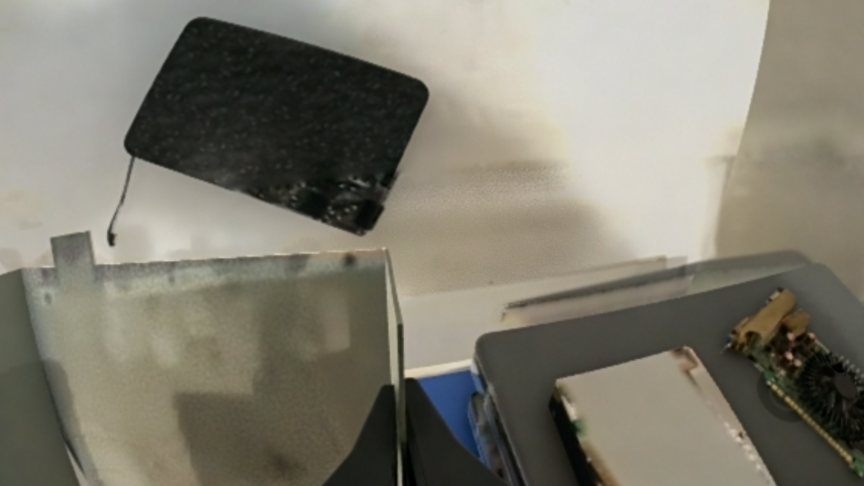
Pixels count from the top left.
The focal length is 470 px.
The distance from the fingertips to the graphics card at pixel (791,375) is 31.4 centimeters.
